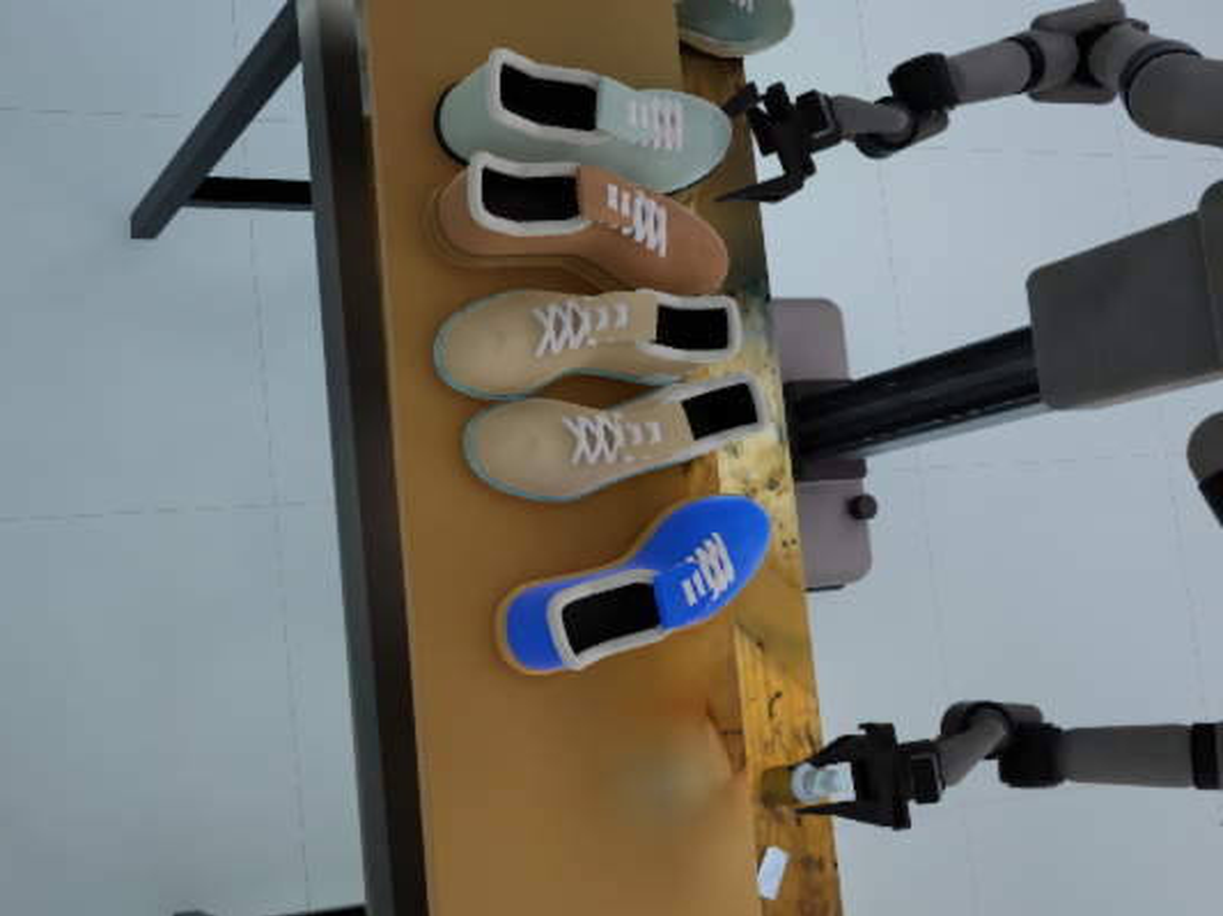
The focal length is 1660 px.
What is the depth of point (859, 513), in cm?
265.2
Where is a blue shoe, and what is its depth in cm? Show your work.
Location: (641, 609)
Edge pixels: (506, 660), (768, 520)
Size in pixels = √((768 - 506)² + (660 - 520)²) = 297 px
Actual size ≈ 26.0 cm
Distance from the camera = focal length · actual size / size in pixels = 1660 · 26.0 / 297 = 145.3 cm
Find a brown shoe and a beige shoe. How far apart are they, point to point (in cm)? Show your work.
Brown shoe: pixel (549, 233), depth ≈ 133.6 cm
Beige shoe: pixel (544, 350), depth ≈ 135.5 cm
Difference across the image ≈ 9.3 cm
Depth difference = 135.5 - 133.6 = 1.9 cm
Distance = √(difference across the image² + depth difference²) = √(9.3² + 1.9²) = 9.5 cm
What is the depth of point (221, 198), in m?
2.31
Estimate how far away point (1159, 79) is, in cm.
162.2
